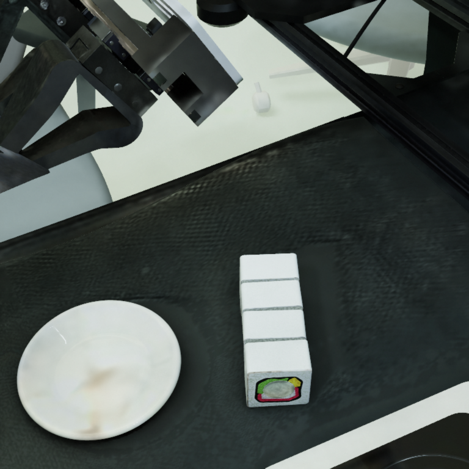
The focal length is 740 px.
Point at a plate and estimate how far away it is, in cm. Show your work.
Position in the image: (89, 347)
Endpoints: (23, 407), (173, 332)
Apparent span = √((173 - 23)² + (407 - 332)²) = 168 px
Actual span ≈ 10.0 cm
Depth = focal length · actual span / apparent span = 740 · 10.0 / 168 = 44.0 cm
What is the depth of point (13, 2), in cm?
32.5
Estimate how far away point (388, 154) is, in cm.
60.4
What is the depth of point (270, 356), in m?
0.420
